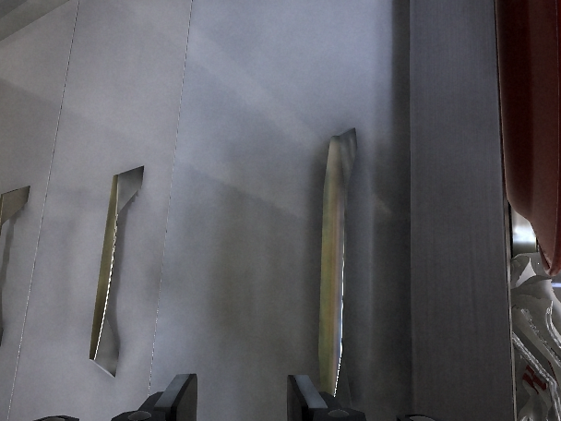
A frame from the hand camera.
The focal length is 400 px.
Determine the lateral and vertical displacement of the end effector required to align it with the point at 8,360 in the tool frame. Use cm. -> left by 25.2 and down by 4.8
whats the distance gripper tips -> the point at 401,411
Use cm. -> 11.4
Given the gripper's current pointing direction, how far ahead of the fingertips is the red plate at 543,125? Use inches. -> 1.1
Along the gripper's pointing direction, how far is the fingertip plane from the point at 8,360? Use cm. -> 29.3
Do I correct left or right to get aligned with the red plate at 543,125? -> right
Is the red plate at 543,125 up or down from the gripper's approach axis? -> up
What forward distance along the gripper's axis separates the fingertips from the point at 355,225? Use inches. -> 3.7
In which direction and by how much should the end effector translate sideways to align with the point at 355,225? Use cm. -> right by 6.7
